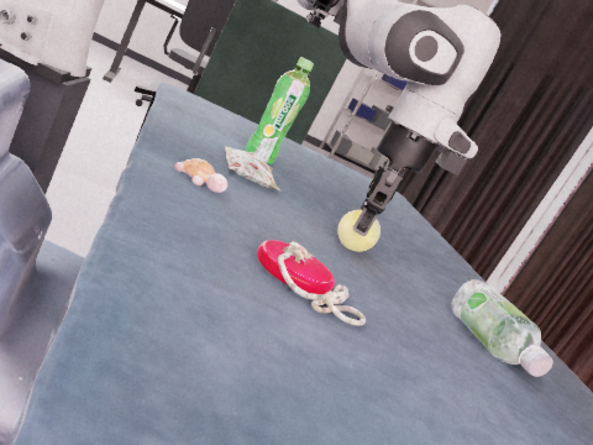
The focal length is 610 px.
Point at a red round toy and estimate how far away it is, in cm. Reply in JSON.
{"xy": [284, 261], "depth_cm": 69.9}
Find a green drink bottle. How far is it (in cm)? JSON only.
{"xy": [279, 118], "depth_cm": 117.5}
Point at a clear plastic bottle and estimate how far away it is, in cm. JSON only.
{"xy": [517, 336], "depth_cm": 76.9}
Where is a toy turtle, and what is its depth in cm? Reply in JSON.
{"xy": [213, 181], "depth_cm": 86.6}
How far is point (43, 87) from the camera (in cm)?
105.5
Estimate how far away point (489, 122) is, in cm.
151.6
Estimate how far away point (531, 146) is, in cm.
138.3
